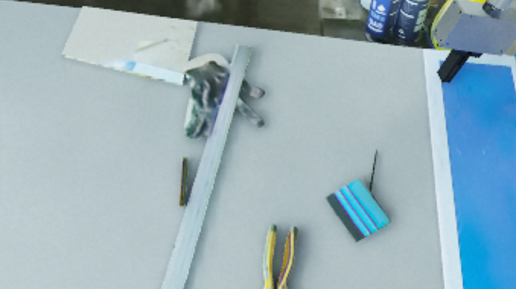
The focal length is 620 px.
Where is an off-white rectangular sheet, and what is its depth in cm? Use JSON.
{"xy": [143, 35], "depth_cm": 130.4}
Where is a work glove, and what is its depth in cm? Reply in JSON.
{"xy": [210, 78], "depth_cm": 122.1}
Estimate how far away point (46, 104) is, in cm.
120.0
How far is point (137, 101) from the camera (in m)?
1.208
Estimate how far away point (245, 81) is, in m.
1.228
